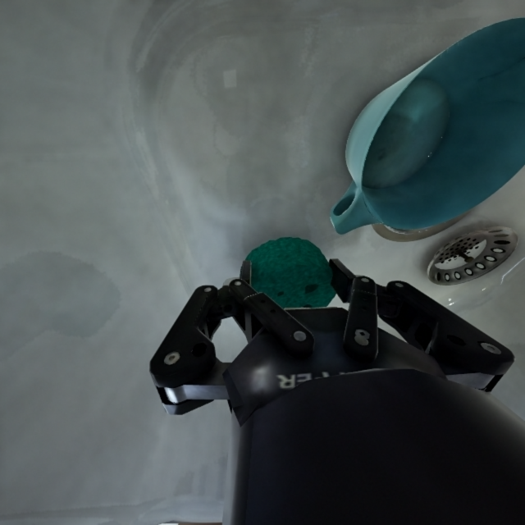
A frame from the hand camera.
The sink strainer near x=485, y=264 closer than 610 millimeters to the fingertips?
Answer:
yes
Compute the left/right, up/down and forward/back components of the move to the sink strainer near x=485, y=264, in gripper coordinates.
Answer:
258 millimeters to the right, 23 millimeters down, 42 millimeters forward
